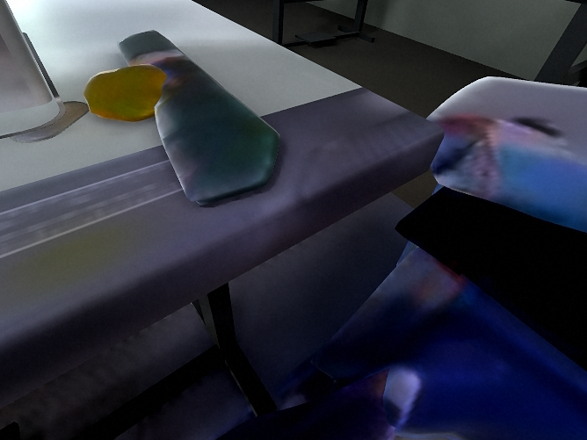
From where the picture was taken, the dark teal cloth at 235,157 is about 5.4 inches away.
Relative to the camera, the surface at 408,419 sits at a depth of 9.5 inches.
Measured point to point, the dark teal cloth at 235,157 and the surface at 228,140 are 0.5 inches apart.
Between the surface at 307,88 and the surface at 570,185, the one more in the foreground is the surface at 307,88.
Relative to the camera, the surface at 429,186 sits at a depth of 53.9 inches.
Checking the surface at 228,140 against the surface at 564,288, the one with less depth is the surface at 228,140.
